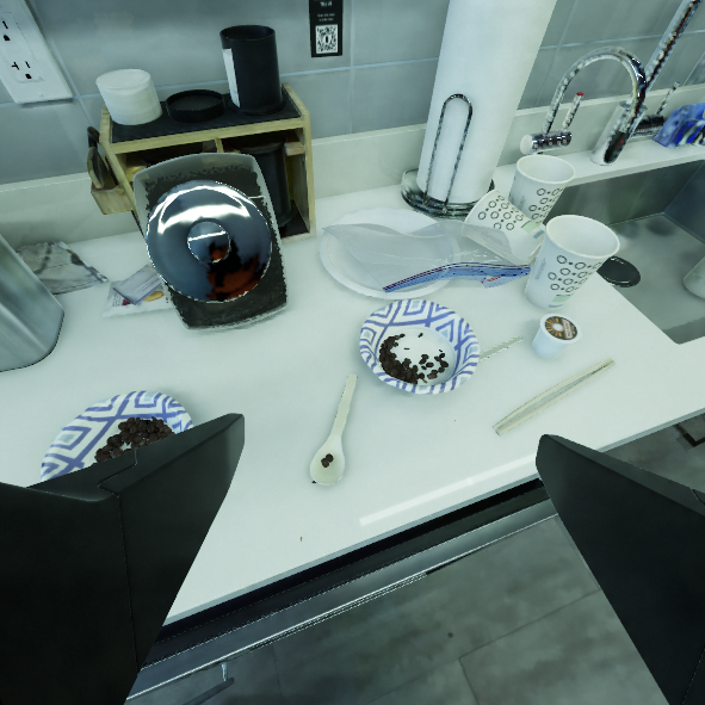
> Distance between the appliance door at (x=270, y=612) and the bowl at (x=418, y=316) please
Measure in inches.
15.2 inches
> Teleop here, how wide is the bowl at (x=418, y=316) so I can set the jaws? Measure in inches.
5.9 inches
